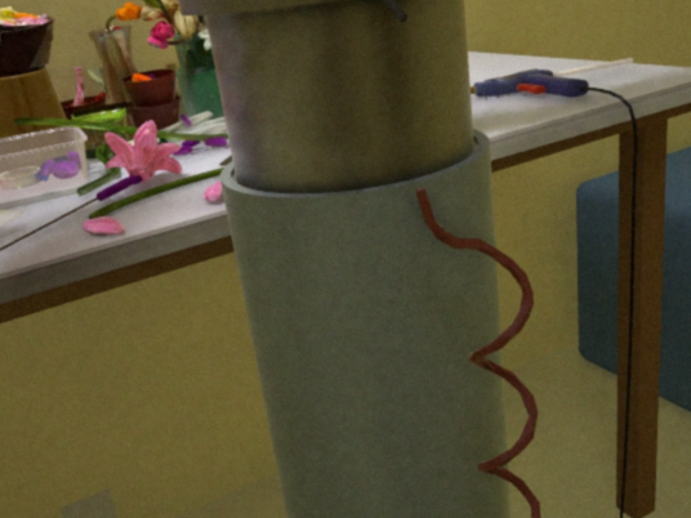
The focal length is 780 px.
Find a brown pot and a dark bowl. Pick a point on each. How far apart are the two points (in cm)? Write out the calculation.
Brown pot: at (156, 86), depth: about 101.8 cm
Dark bowl: at (16, 49), depth: about 93.5 cm
Difference in the image plane: about 15.1 cm
Depth difference = 101.8 - 93.5 = 8.3 cm
Total distance = sqrt(difference in the image plane^2 + depth difference^2) = sqrt(15.1^2 + 8.3^2) = 17.2 cm
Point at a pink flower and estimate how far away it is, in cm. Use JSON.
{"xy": [147, 156], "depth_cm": 85.4}
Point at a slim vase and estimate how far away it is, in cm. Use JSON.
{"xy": [111, 49], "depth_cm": 104.9}
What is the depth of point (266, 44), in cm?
42.2
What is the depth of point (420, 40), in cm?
42.5
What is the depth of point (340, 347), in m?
0.474
